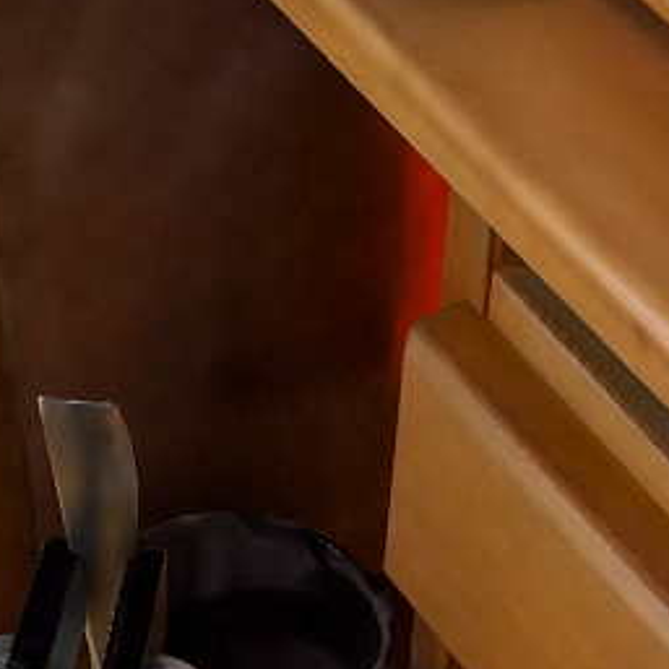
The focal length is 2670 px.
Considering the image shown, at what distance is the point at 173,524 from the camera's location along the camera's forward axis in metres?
0.752

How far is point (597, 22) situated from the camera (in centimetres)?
46.5

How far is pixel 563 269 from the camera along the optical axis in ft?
1.460

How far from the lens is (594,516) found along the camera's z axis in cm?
57.1

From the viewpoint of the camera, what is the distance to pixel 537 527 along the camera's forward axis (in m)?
0.583

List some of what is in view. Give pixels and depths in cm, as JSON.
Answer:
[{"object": "silver utensil", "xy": [100, 493], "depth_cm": 46.4}]

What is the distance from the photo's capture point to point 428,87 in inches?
18.40

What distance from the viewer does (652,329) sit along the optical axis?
426mm

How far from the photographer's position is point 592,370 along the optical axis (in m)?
0.583
